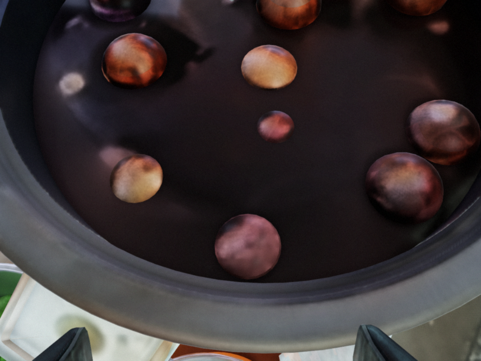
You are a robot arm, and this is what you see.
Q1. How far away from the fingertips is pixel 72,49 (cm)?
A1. About 27.2 cm

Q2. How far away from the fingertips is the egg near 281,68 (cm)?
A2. About 22.4 cm

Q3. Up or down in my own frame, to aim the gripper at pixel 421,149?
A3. Down

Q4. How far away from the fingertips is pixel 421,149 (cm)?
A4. About 21.3 cm

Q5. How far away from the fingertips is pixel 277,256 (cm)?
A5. About 15.0 cm

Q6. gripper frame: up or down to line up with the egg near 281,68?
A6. Up

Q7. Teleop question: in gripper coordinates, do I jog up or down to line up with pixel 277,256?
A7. Down

